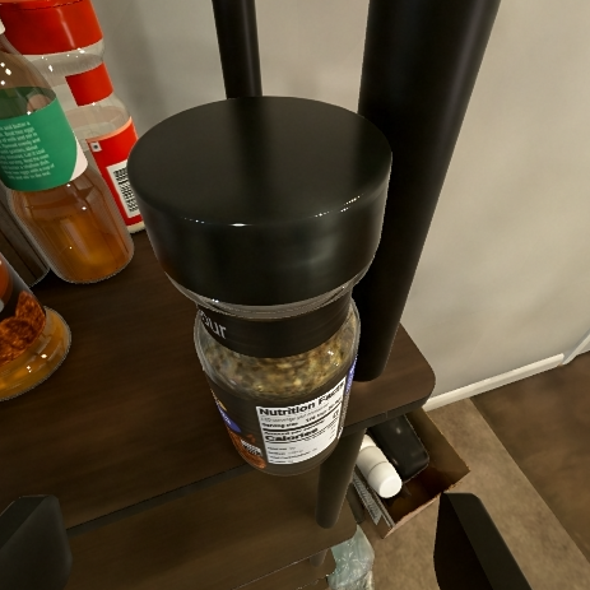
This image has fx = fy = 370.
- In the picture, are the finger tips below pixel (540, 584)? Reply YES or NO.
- NO.
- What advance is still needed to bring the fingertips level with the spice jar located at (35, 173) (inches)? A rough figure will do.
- 5 inches in the pointing direction.
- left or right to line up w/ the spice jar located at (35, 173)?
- From what I can see, left.
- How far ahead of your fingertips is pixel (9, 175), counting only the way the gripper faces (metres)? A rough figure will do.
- Roughly 0.12 metres ahead of the tips.
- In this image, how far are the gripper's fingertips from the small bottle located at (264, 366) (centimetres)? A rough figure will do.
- I estimate 3 centimetres.
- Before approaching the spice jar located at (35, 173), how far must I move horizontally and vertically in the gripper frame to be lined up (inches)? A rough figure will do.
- Shift 5 inches to the left and 3 inches up.
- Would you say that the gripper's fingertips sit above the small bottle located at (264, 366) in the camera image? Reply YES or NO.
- NO.
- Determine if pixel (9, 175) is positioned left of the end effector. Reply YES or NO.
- YES.
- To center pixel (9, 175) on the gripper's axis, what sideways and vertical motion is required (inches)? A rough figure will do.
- In the tool frame, pointing the fingers straight at pixel (9, 175) calls for a shift of 5 inches to the left and 3 inches up.
